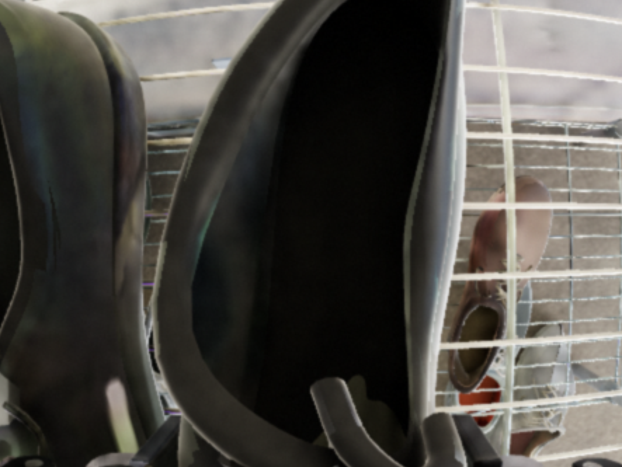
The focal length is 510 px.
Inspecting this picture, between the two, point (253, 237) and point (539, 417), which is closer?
point (253, 237)

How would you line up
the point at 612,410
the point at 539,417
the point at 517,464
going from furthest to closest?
the point at 612,410 → the point at 539,417 → the point at 517,464

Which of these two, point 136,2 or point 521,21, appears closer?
point 136,2

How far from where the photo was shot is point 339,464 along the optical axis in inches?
3.58

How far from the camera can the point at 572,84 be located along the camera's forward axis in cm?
58.1

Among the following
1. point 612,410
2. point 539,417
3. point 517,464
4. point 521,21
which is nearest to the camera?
point 517,464

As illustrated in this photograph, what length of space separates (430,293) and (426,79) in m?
0.071

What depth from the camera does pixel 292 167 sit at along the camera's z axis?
15.4cm

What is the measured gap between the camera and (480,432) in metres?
0.123

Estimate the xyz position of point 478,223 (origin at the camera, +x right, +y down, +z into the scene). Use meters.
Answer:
(0.210, -0.013, 0.616)

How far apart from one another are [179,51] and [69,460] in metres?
0.388

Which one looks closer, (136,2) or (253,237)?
(253,237)

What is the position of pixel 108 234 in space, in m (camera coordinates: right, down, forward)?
(-0.075, 0.000, 0.180)

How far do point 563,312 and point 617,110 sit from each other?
34.8 cm

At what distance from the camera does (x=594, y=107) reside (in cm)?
69.8

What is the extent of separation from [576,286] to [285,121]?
776 millimetres

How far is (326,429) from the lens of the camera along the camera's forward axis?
0.291 ft

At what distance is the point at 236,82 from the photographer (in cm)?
10.3

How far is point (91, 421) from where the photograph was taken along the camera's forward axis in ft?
0.530

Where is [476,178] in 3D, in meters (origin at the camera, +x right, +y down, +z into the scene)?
(0.263, -0.088, 0.777)

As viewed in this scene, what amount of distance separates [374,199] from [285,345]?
0.174ft

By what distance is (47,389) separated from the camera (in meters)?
0.148

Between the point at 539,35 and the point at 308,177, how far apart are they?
14.97 inches
